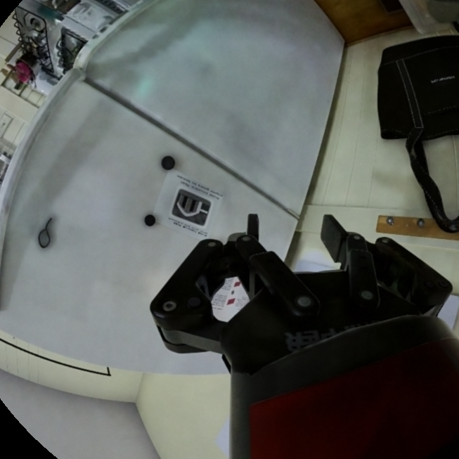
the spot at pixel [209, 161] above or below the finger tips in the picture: Above.
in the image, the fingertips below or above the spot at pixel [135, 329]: Above.
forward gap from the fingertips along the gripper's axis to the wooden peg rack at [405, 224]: 228 mm.
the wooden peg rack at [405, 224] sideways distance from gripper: 340 mm right.
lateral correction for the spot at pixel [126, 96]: Left.
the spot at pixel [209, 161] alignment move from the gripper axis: 120 mm left, 6 mm up.
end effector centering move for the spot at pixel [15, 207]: 438 mm left, 4 mm up.
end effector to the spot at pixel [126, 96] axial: 238 mm.
